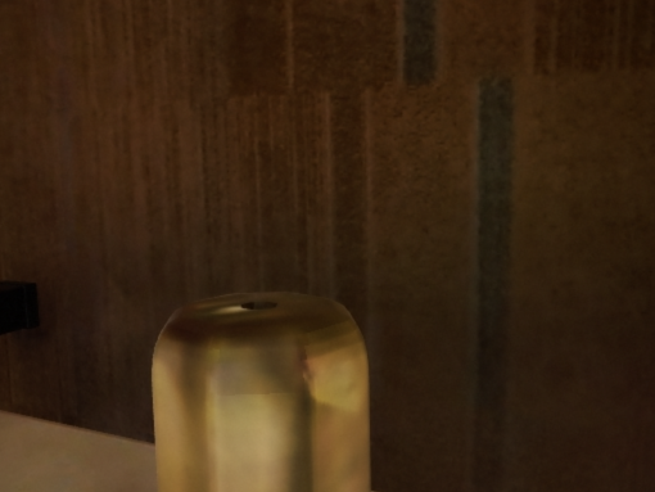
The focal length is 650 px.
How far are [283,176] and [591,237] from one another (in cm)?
44.7

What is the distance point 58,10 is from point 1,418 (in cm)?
88.4

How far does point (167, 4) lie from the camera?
1063 mm

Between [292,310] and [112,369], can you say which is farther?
[112,369]

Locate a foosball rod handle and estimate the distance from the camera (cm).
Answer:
(271,379), 9.0 cm

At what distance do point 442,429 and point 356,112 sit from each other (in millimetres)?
477

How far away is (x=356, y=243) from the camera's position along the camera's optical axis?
0.974 m

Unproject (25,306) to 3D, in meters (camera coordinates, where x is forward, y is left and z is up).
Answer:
(1.241, 0.587, -0.117)

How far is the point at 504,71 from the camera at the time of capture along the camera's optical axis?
860 mm

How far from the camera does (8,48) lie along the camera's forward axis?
122.3cm

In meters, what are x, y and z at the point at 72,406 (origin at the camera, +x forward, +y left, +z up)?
(1.268, 0.506, -0.319)

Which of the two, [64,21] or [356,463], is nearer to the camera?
[356,463]

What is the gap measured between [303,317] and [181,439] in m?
0.025

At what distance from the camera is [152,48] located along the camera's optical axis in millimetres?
1086

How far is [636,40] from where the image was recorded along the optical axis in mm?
795

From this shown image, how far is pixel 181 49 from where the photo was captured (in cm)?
106.2

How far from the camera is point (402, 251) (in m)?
0.945

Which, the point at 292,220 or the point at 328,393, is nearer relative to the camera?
the point at 328,393
